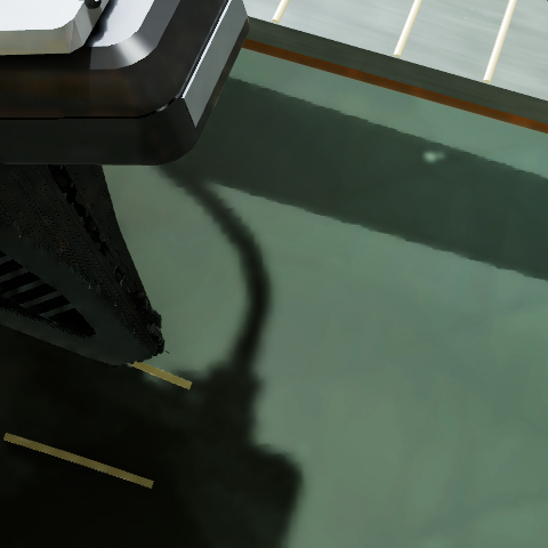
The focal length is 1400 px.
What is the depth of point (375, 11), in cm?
35.5
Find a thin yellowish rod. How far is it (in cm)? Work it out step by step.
Pixel: (98, 466)
Edge pixels: (4, 435), (152, 484)
Span in pixels = √((152 - 4)² + (484 - 435)²) = 156 px
Actual span ≈ 3.8 cm
Depth = focal length · actual span / span in pixels = 1400 · 3.8 / 156 = 34.1 cm
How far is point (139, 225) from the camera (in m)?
0.380
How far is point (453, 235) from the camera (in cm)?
39.0
